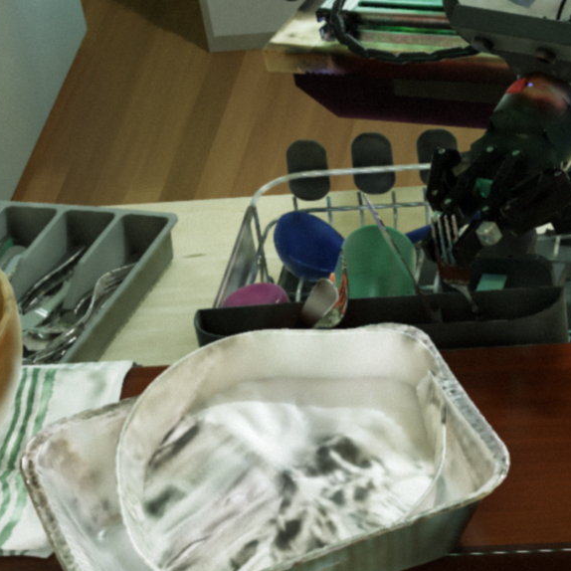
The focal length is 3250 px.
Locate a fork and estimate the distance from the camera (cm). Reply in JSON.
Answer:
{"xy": [463, 277], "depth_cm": 254.3}

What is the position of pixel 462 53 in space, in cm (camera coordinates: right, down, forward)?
(14.2, -18.7, 261.9)

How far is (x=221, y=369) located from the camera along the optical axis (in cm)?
244.5

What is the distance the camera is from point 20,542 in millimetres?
2419

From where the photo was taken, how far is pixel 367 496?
2364 mm

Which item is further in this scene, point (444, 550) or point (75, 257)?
point (75, 257)

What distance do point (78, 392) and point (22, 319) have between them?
0.396 metres

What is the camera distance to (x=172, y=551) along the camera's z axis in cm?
234.7

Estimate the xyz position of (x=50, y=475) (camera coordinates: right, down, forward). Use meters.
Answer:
(-0.174, 0.141, 2.407)

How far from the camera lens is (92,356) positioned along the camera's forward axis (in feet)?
9.592

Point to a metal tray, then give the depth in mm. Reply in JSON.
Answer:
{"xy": [63, 457], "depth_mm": 2422}

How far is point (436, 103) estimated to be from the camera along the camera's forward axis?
3424mm

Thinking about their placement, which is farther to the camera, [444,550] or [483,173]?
[483,173]

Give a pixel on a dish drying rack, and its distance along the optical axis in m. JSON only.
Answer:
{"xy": [365, 151], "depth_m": 2.923}

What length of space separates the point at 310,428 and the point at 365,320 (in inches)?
9.39

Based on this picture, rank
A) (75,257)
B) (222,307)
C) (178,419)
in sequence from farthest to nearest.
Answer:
1. (75,257)
2. (222,307)
3. (178,419)

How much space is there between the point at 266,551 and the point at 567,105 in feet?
1.547

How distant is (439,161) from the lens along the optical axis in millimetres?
2595

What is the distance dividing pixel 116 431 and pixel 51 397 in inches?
6.06

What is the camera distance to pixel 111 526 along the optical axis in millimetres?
2430
